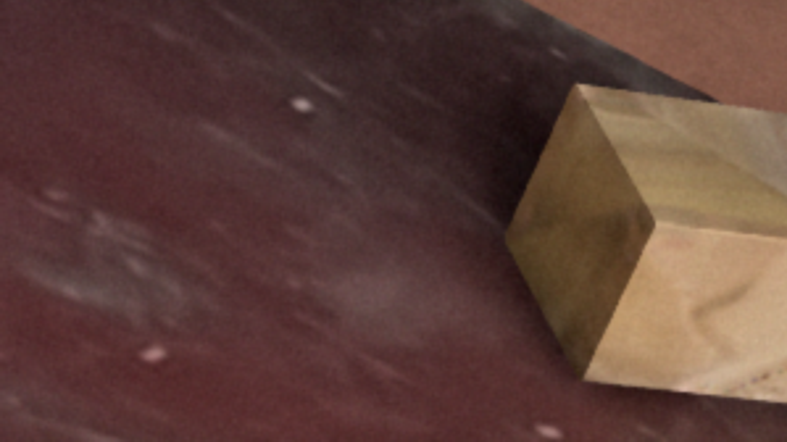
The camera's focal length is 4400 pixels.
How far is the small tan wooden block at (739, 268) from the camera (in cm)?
61.1
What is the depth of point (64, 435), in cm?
54.5
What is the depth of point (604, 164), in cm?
59.5
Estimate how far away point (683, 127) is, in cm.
60.4
